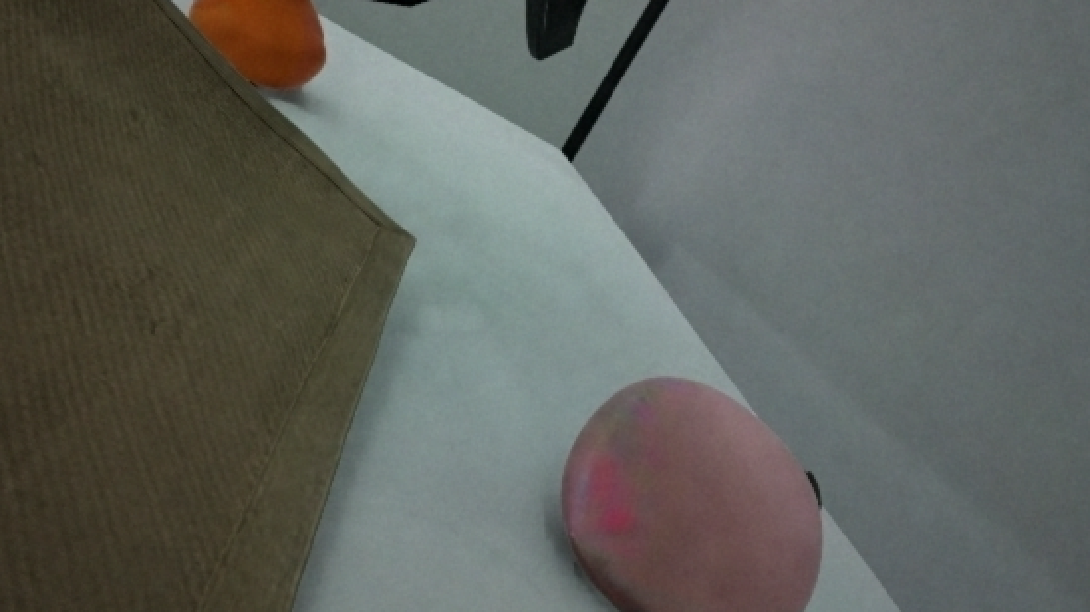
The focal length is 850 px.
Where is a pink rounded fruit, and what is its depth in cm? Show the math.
Pixel: (707, 507)
Opposite edges: (618, 609), (770, 427)
Span in the image = sqrt((770 - 618)^2 + (609 - 427)^2) = 237 px
Physical span: about 5.9 cm
Distance from the camera = focal length * physical span / span in the image = 850 * 5.9 / 237 = 21.2 cm
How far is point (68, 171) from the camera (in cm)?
19.3
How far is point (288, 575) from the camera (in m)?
0.150
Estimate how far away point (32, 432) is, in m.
0.136
